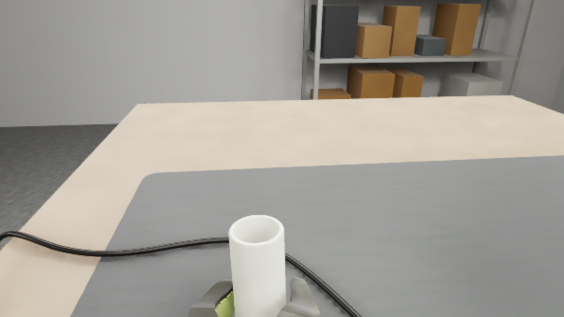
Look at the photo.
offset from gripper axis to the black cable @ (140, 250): 0.097 metres left, 0.051 metres down.
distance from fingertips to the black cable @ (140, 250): 0.146 metres.
